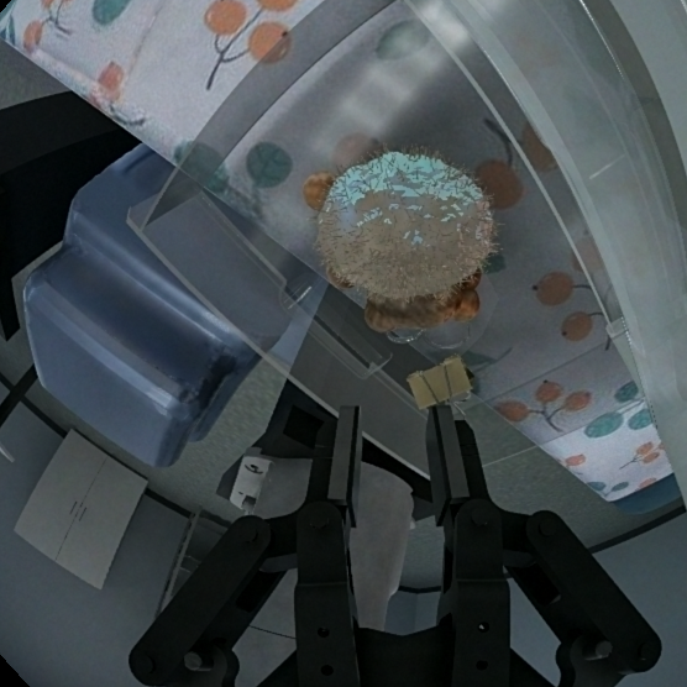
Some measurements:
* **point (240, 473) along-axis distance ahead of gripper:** 8 cm
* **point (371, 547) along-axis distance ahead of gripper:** 1 cm
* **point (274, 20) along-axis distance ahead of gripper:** 9 cm
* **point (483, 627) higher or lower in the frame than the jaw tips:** Lower
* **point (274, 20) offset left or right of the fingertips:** Left 5 cm
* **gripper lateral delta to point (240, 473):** Left 13 cm
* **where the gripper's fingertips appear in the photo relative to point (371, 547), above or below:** Above
